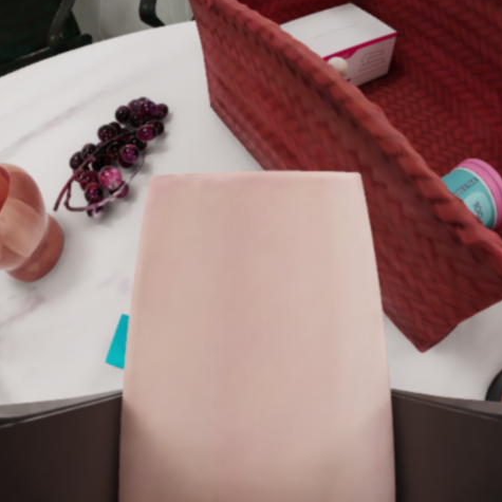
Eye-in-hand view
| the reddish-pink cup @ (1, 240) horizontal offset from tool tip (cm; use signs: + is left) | +19.7 |
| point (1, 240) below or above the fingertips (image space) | above |
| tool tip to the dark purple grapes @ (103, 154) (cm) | 34.0 |
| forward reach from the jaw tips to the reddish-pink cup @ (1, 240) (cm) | 16.1 |
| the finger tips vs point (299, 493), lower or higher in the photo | higher |
